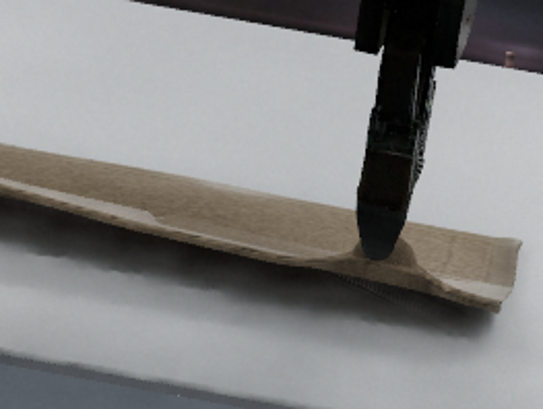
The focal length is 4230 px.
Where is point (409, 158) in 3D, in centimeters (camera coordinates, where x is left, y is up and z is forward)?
(-7.2, 2.4, 220.9)

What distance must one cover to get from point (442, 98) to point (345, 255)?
0.405 metres

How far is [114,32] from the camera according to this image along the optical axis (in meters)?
2.689

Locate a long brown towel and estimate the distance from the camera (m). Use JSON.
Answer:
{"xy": [321, 232], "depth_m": 2.391}

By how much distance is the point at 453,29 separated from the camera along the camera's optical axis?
2.170m

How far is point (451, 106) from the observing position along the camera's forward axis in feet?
8.693

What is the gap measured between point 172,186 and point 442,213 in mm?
166

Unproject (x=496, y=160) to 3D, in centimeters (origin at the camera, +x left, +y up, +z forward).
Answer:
(-13.7, 2.7, 256.8)

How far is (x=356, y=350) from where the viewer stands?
225.4 cm

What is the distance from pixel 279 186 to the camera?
2470 mm

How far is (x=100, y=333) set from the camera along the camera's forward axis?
2.224 meters

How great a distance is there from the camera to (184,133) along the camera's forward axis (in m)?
2.532

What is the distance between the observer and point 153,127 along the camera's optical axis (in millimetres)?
2534

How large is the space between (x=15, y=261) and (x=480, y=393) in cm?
27.0
